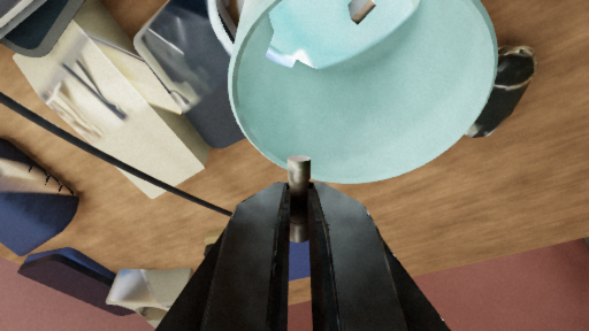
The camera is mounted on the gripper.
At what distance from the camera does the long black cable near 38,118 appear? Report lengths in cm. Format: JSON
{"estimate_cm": 13.7}
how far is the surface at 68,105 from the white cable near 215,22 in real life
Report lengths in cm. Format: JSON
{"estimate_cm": 10.2}
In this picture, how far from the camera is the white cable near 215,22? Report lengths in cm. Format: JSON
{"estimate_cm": 16.8}
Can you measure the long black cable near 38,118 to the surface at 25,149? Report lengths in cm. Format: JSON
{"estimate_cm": 16.4}
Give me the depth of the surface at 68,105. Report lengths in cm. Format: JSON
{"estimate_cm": 19.8}
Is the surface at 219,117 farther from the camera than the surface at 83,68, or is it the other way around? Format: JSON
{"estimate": "surface at 219,117"}
